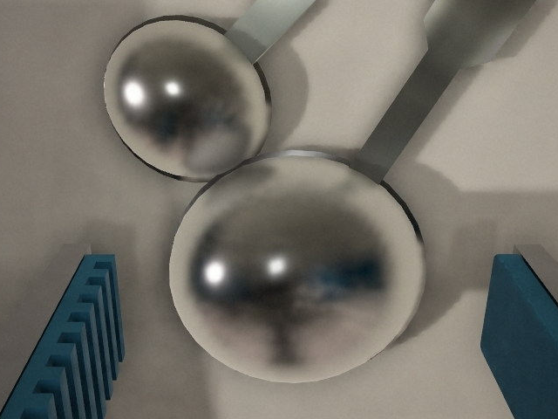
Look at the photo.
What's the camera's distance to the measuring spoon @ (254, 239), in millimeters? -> Approximately 90 millimeters
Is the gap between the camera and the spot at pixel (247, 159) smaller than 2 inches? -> No
